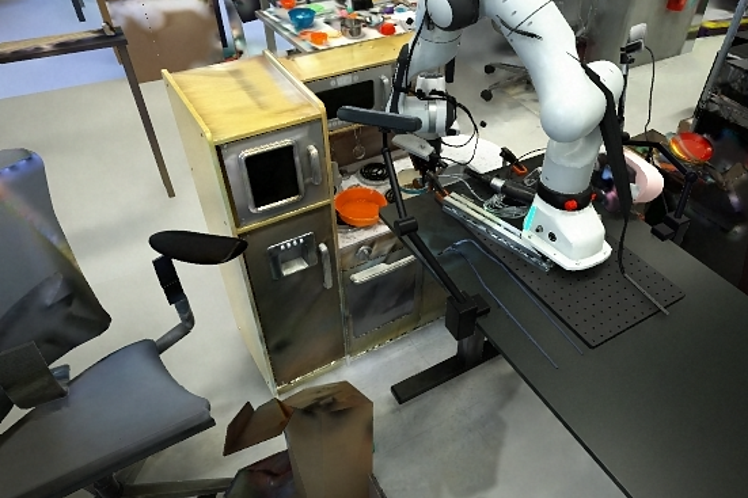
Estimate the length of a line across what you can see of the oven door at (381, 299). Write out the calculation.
True size: about 29.8 cm
Edge pixels: (346, 314), (422, 284)
Size in the image = sqrt((422 - 346)^2 + (314 - 284)^2) = 82 px
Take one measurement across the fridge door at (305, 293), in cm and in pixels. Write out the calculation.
True size: about 25.2 cm
Edge pixels: (257, 306), (337, 286)
Size in the image = sqrt((337 - 257)^2 + (306 - 286)^2) = 82 px
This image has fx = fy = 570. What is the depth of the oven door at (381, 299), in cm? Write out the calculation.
Distance = focal length * true size / size in the image = 570 * 29.8 / 82 = 207.1 cm
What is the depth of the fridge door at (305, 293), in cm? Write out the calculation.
Distance = focal length * true size / size in the image = 570 * 25.2 / 82 = 175.2 cm
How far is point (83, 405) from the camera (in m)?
1.325
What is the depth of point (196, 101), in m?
1.383
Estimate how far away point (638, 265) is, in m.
1.367
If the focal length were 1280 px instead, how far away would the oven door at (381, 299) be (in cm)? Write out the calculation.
Distance = focal length * true size / size in the image = 1280 * 29.8 / 82 = 465.2 cm
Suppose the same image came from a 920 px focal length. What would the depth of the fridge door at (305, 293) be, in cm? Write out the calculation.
Distance = focal length * true size / size in the image = 920 * 25.2 / 82 = 282.7 cm
